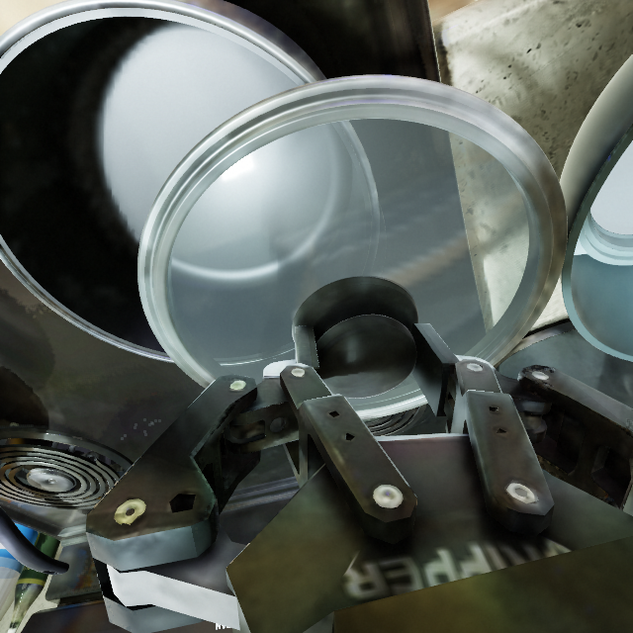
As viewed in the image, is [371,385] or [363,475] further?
[371,385]

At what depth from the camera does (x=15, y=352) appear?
15.78 inches

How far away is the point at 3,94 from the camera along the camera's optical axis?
0.174 m

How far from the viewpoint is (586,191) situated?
23.1 centimetres

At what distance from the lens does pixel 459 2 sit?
40.7 cm

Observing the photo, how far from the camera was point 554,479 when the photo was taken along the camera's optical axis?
91 mm

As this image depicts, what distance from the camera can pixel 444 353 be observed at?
5.70 inches

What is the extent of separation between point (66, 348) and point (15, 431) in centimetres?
17.9

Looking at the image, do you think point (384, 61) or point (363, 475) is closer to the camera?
point (363, 475)

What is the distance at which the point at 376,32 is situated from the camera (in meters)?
0.232

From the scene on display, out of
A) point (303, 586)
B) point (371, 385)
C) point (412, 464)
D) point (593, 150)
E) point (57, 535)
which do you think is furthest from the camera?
point (57, 535)

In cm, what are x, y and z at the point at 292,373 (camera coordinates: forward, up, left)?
(12.6, -1.7, 0.7)

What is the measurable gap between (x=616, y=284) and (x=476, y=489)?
361 mm

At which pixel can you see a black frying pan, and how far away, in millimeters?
[22,548], 526 millimeters

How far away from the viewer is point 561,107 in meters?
0.312

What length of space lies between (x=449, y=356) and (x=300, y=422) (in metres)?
0.063

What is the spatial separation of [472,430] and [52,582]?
852 mm

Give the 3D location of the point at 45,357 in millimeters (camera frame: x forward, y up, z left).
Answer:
(407, -41, 269)
